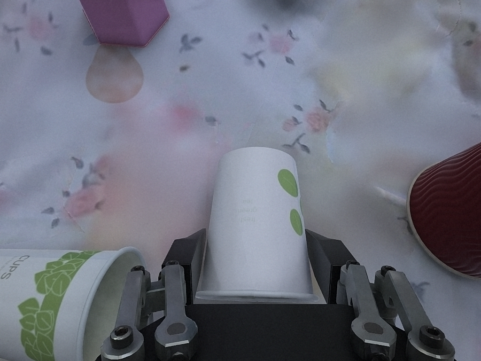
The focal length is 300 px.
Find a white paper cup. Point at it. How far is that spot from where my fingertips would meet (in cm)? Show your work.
Where the fingertips would meet: pixel (254, 232), depth ≈ 19.1 cm
White paper cup: pixel (271, 269), depth ≈ 14.0 cm
Ahead = object depth - fingertip depth = 14.0 - 19.1 = -5.1 cm
Right of the fingertips ≈ 0.6 cm
Down from the fingertips ≈ 0.9 cm
Total distance = √(ahead² + right² + down²) = √((-5.1)² + 0.6² + 0.9²) = 5.2 cm
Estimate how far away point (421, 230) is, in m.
0.208
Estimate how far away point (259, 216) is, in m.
0.153
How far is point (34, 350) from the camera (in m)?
0.142
